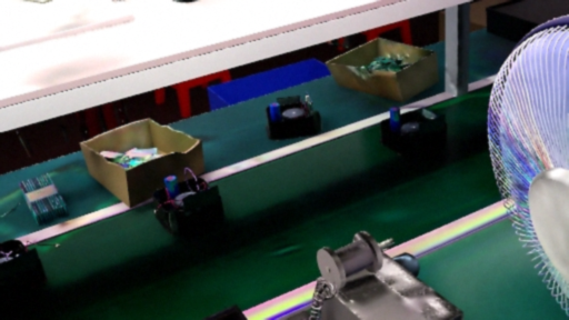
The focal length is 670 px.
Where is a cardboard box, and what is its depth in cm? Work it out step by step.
Position in the image: (380, 85)
Endpoints: (337, 57), (438, 81)
Apparent size = sqrt((438 - 337)^2 + (81 - 57)^2) = 104 px
Physical size ≈ 27.4 cm
Distance = focal length * physical size / apparent size = 670 * 27.4 / 104 = 176.5 cm
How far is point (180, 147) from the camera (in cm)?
149.1
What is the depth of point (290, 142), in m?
1.545
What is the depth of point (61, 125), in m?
1.394
